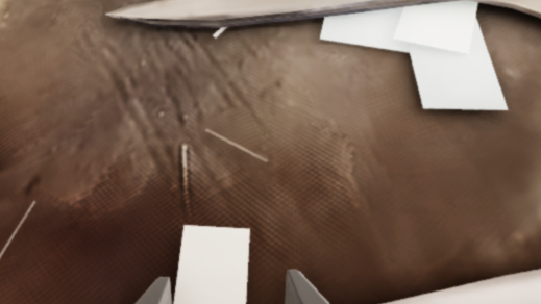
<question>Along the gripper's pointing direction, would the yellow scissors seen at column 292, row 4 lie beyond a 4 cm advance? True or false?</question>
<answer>true</answer>
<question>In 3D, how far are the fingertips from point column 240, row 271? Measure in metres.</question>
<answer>Around 0.016 m, I'd say.</answer>
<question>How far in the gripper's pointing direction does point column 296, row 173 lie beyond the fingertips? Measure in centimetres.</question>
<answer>3.9 cm along the approach axis.</answer>
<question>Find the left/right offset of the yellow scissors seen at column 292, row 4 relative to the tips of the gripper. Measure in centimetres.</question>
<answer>That's 2.7 cm to the right.</answer>
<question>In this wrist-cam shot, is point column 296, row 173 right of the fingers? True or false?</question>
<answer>true</answer>
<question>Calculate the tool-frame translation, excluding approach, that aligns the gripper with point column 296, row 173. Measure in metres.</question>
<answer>It's 0.024 m to the right and 0.015 m up in the gripper's frame.</answer>
